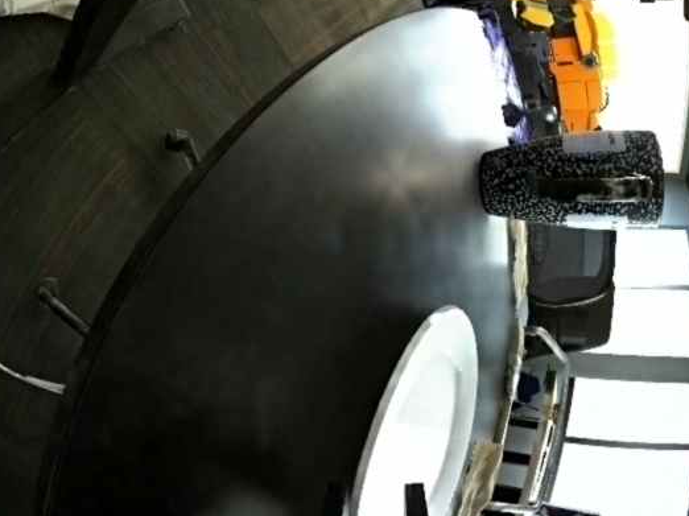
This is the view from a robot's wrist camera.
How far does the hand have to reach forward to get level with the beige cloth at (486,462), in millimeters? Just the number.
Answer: 217
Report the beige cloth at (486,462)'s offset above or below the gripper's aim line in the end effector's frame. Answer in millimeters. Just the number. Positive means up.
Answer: -153
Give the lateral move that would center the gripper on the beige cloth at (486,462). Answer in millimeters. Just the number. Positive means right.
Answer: 117
